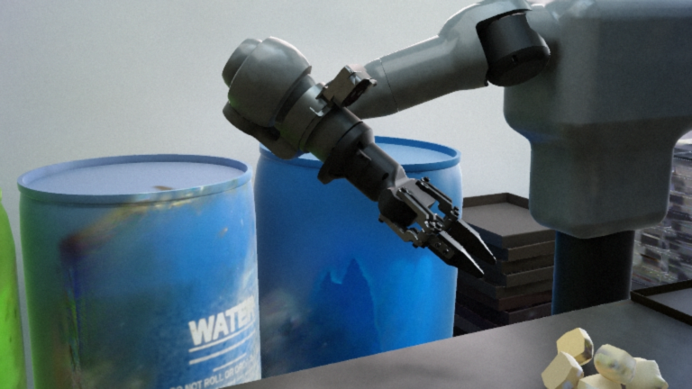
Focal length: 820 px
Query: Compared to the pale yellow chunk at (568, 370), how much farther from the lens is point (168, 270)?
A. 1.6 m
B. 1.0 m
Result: B
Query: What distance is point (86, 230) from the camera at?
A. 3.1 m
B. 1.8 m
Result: B
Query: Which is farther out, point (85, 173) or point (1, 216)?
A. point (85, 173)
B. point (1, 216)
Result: A
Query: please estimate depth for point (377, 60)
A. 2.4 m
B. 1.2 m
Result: B
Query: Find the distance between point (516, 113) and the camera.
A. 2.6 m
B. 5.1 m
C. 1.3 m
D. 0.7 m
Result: C
